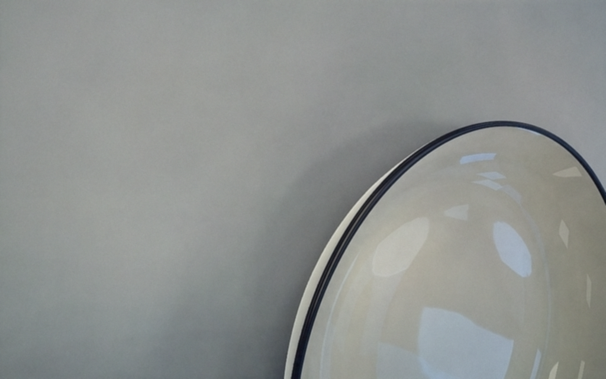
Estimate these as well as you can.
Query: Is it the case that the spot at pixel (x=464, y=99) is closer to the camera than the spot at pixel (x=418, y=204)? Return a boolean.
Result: false
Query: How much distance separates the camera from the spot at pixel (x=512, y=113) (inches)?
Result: 7.9 inches
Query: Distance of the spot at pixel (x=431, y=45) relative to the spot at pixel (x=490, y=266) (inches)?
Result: 4.0 inches
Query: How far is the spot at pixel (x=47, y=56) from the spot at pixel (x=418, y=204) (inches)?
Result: 5.2 inches
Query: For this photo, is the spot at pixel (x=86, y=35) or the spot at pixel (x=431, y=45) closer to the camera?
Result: the spot at pixel (x=86, y=35)
